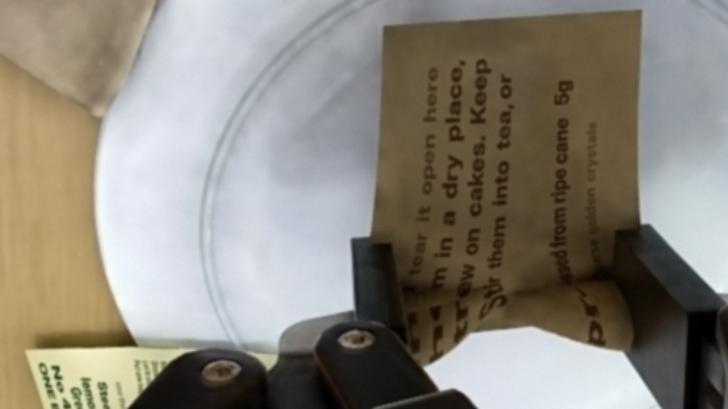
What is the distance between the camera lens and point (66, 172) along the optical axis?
20.0 centimetres

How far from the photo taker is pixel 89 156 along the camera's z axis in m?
0.20

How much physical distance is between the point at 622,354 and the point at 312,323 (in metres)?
0.11

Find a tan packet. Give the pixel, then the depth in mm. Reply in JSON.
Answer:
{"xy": [482, 98], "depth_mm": 152}

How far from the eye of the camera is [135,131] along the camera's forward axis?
19.1 cm

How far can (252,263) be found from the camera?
0.20 m

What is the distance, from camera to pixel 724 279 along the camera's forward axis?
0.21m

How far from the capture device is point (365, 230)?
0.20 metres

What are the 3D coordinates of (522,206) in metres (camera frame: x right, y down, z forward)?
(0.028, 0.000, 0.158)

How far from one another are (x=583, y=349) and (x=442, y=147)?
9.2 cm

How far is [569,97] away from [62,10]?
0.326 ft

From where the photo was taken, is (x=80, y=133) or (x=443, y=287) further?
(x=80, y=133)

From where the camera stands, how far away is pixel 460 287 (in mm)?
167

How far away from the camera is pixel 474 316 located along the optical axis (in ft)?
0.54

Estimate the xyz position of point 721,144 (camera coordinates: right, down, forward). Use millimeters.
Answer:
(78, -13, 194)

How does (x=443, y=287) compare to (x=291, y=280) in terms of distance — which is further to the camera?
(x=291, y=280)

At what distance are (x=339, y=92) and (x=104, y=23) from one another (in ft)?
0.16
